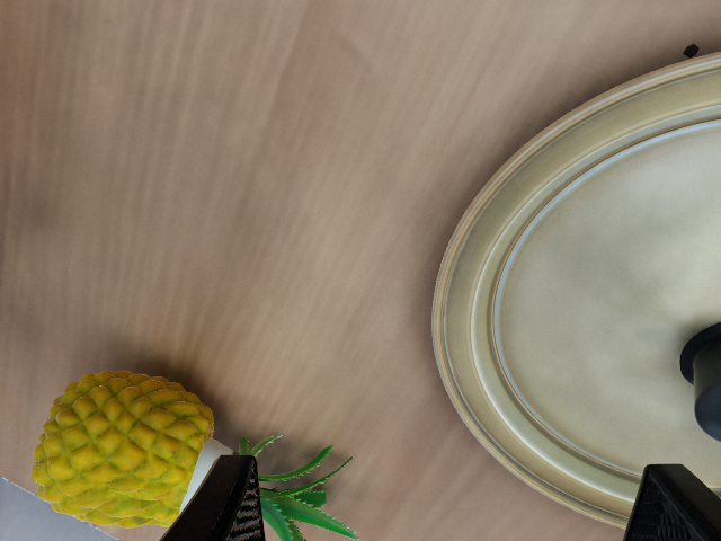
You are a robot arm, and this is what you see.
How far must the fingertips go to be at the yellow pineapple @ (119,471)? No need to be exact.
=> 16 centimetres
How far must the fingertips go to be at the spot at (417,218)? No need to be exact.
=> 10 centimetres
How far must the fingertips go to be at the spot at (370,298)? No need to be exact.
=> 11 centimetres
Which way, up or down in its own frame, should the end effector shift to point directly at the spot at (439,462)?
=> down
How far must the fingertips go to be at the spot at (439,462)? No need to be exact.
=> 14 centimetres
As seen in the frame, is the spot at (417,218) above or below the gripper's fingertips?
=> above
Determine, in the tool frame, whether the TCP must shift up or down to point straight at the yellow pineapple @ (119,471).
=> down
